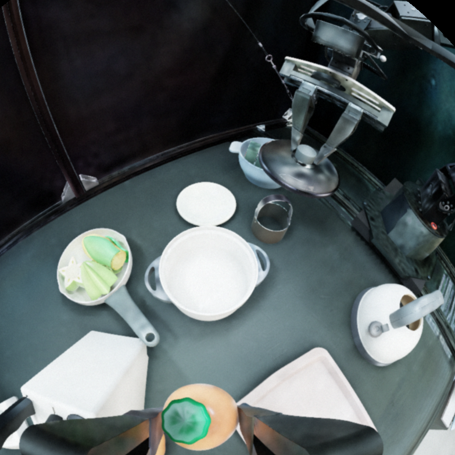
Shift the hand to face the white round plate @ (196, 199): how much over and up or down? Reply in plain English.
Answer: In the plane perpendicular to the gripper's axis, the tool must move to align with the white round plate @ (196, 199) by 0.016 meters to the left and 0.211 meters up.
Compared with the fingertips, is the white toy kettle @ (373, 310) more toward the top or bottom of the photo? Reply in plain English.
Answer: The white toy kettle @ (373, 310) is nearer the top of the photo than the fingertips.
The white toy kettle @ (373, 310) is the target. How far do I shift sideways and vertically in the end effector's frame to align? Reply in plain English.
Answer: To center the white toy kettle @ (373, 310) on the tool axis, the gripper moves 0.228 meters to the right and 0.025 meters up.
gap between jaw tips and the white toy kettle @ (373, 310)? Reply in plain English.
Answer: The Euclidean distance from the gripper fingertips to the white toy kettle @ (373, 310) is 0.267 meters.
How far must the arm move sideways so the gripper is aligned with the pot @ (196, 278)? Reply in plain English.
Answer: The lateral move that lines the hand up with the pot @ (196, 278) is 0.012 meters to the left.
